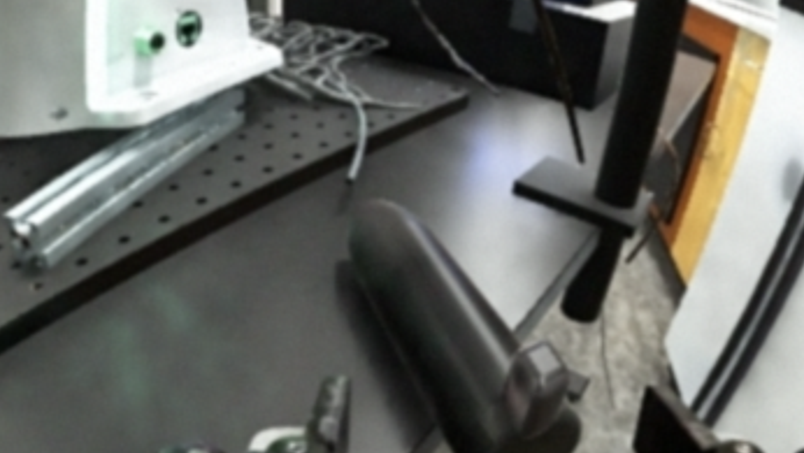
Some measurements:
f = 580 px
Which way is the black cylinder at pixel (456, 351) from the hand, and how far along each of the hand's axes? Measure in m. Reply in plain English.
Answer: The fingertips need to go 0.009 m left, 0.007 m up and 0.019 m forward.
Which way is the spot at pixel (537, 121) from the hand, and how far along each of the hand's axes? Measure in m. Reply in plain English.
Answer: The fingertips need to go 0.093 m right, 0.089 m up and 0.351 m forward.
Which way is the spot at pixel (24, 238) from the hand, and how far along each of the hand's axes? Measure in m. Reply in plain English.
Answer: The fingertips need to go 0.200 m left, 0.036 m up and 0.072 m forward.
